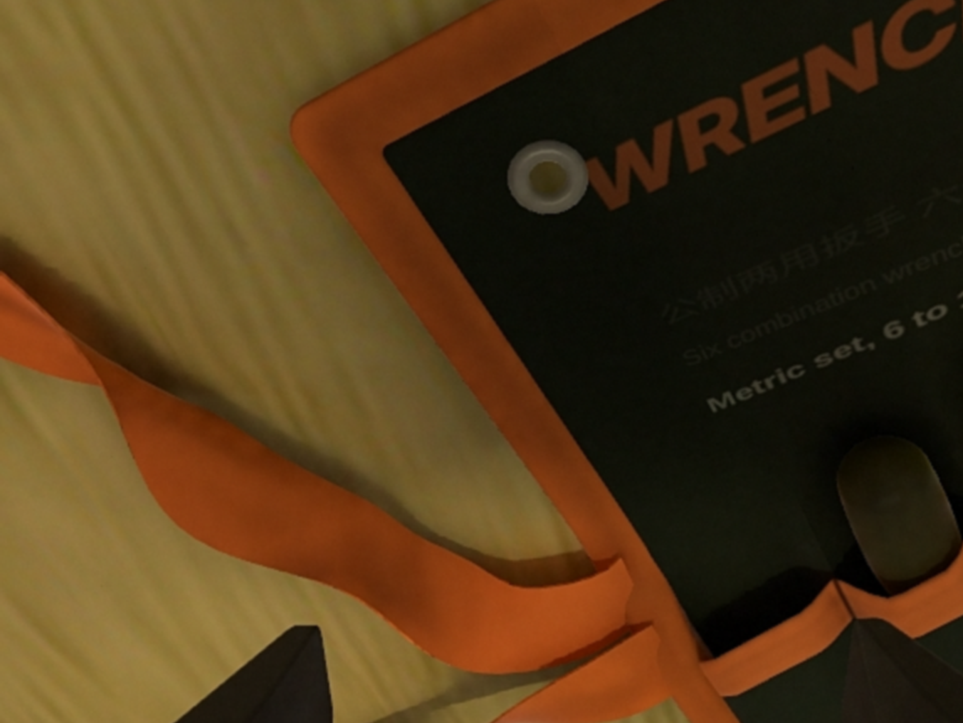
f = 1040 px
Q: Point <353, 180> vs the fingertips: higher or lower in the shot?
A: higher
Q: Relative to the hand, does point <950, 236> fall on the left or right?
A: right
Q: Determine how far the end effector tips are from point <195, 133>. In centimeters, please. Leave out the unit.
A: 8.9
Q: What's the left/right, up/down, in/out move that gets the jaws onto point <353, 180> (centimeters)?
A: left by 3.2 / up by 3.7 / forward by 5.5
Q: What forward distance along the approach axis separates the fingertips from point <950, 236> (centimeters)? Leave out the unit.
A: 5.8
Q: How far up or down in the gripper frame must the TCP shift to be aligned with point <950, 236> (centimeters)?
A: up by 2.8
